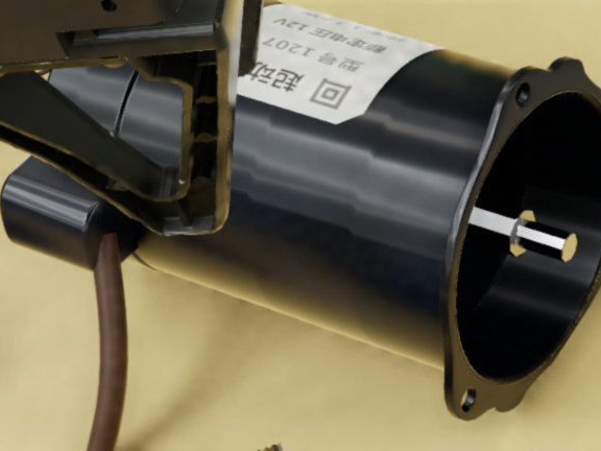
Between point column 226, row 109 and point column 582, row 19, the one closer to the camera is point column 226, row 109.
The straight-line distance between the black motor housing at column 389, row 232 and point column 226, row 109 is 9cm.
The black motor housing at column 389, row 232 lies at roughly 55cm from the camera.
